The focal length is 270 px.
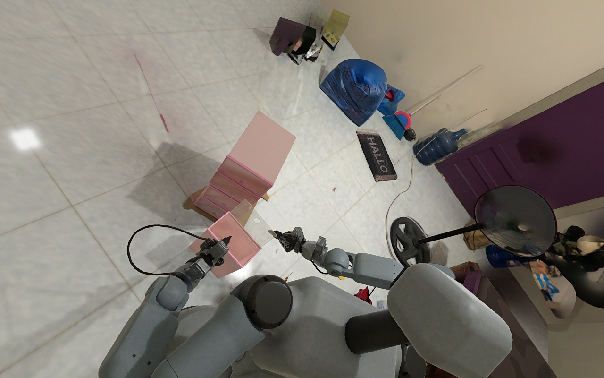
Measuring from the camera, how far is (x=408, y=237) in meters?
2.109

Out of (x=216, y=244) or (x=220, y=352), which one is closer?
(x=220, y=352)

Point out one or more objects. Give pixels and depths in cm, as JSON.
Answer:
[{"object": "pink box", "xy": [247, 162], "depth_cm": 102.5}, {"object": "black doormat", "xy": [367, 142], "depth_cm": 238.7}]

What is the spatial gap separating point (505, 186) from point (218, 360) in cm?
168.1

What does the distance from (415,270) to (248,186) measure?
0.763 m

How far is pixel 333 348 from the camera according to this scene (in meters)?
0.548

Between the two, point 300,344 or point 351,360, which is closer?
point 300,344

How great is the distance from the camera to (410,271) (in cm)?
47.5

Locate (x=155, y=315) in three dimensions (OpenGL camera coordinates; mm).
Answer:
(-325, -281, -600)

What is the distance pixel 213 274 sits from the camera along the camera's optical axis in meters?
1.249

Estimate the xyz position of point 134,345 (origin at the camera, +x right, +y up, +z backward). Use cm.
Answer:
(-32.4, -30.2, -52.4)

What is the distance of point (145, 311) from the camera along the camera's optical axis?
1.942 feet

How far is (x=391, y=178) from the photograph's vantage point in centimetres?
238.3

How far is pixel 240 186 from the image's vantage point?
1.106 metres

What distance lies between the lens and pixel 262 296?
52.2cm

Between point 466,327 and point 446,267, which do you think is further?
point 446,267

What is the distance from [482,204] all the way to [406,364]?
1.326 meters

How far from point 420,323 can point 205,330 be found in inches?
14.49
